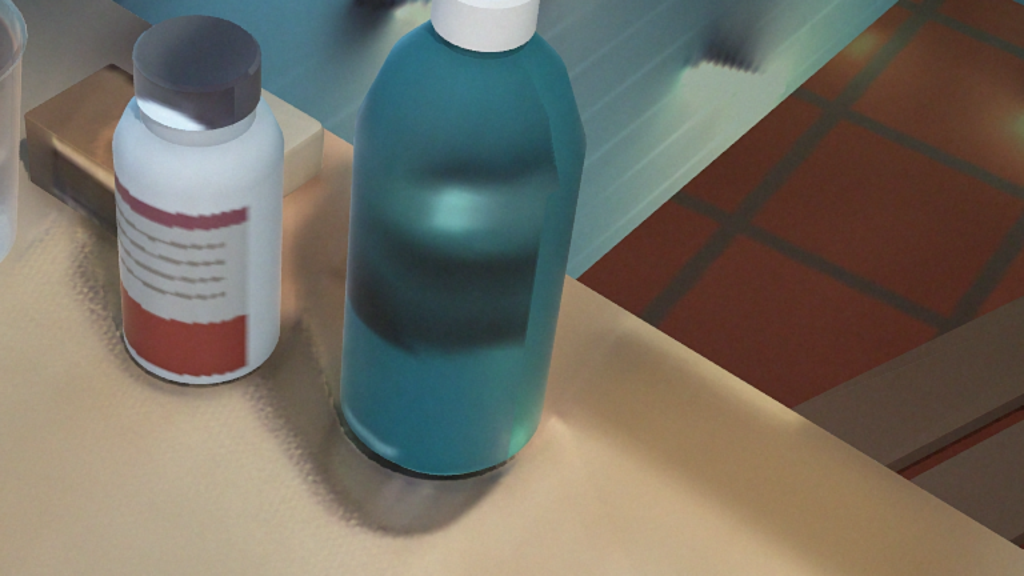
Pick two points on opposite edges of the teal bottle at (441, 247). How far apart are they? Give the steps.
Actual span ≈ 7.4 cm
Opposite edges: (348, 237), (567, 262)
Span in the image = √((567 - 348)² + (262 - 237)²) = 220 px
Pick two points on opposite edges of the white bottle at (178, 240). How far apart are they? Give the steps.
Actual span ≈ 5.8 cm
Opposite edges: (117, 240), (282, 240)
Span in the image = 282 - 117 = 165 px
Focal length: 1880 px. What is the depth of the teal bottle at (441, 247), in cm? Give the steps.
Depth = focal length · actual span / span in the image = 1880 · 7.4 / 220 = 63.2 cm
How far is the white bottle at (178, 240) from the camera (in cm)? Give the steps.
Depth = focal length · actual span / span in the image = 1880 · 5.8 / 165 = 66.1 cm
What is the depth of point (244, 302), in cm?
67.8
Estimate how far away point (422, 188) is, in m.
0.585
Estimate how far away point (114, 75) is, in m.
0.774
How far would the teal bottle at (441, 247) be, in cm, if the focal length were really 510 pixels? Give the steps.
Depth = focal length · actual span / span in the image = 510 · 7.4 / 220 = 17.2 cm
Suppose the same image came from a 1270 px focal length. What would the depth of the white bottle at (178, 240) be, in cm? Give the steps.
Depth = focal length · actual span / span in the image = 1270 · 5.8 / 165 = 44.6 cm
